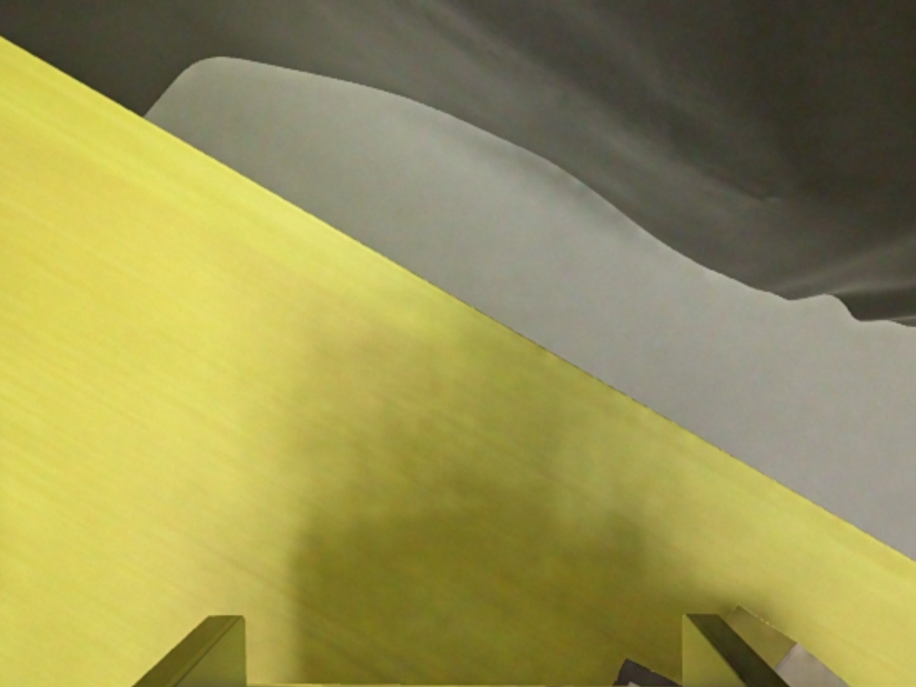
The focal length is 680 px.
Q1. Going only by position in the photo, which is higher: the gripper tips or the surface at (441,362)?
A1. the surface at (441,362)

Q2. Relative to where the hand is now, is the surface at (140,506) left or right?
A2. left

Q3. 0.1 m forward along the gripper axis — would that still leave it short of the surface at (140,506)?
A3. no

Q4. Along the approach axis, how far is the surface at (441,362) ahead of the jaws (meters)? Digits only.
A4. 0.075

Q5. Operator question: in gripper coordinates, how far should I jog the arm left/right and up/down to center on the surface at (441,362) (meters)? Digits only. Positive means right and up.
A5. -0.009, 0.059

